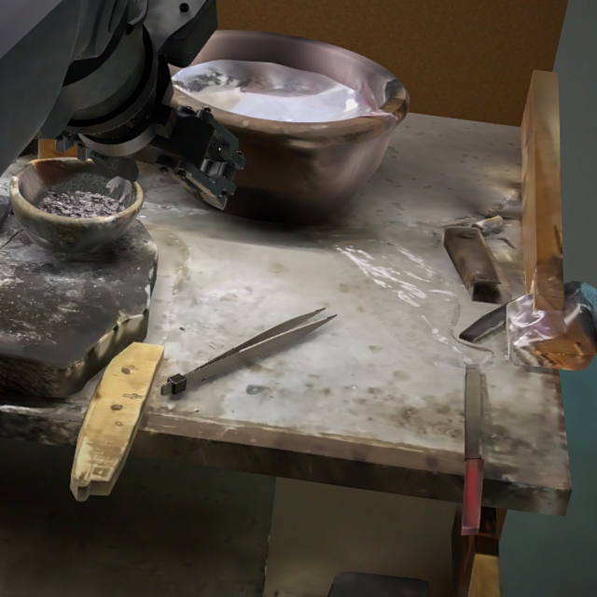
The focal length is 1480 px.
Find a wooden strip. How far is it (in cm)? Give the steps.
Position in the image: (104, 455)
Edge pixels: (85, 410), (136, 429)
Apparent size = √((136 − 85)² + (429 − 410)²) = 54 px
Physical size ≈ 3.7 cm
Depth = focal length × physical size / apparent size = 1480 × 3.7 / 54 = 101.4 cm
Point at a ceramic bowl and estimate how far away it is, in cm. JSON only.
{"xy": [70, 175], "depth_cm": 112.8}
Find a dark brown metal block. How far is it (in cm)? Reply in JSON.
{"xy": [468, 263], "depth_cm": 118.4}
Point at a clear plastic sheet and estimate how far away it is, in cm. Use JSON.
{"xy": [426, 330], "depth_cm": 110.7}
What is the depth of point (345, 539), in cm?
107.9
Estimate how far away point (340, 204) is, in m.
1.261
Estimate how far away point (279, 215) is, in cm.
123.7
